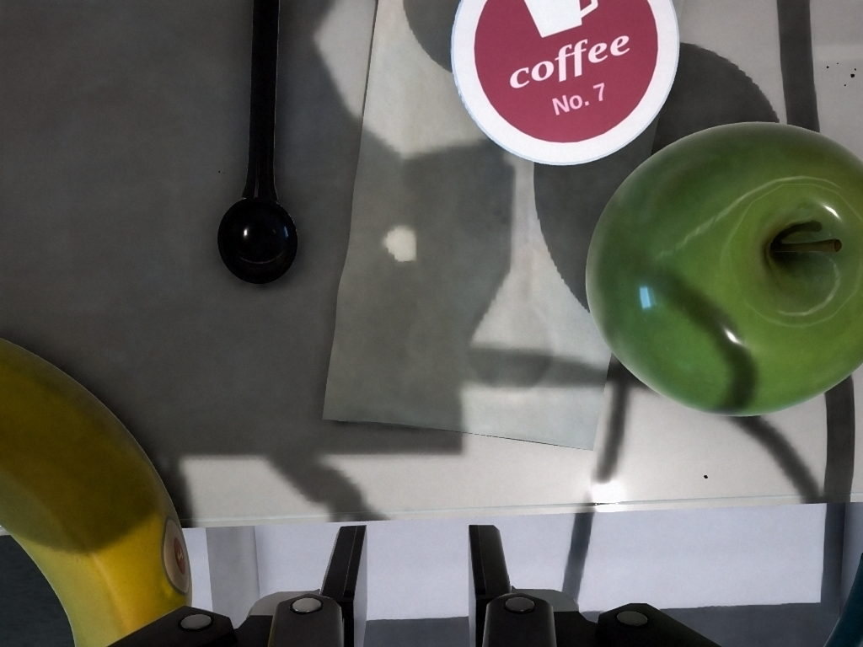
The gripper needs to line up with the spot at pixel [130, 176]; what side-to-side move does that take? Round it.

I need to move sideways to line up with the spot at pixel [130, 176], and the move is 0.08 metres left.

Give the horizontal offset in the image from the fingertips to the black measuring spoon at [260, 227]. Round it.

The side offset from the fingertips to the black measuring spoon at [260, 227] works out to 0.04 metres left.

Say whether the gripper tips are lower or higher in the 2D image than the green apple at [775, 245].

In the 2D image, the gripper tips appear lower than the green apple at [775, 245].

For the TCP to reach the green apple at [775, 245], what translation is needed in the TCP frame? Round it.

Expressed in the hand's own frame, the displacement to the green apple at [775, 245] is 0.08 metres right, 0.07 metres up and 0.01 metres forward.

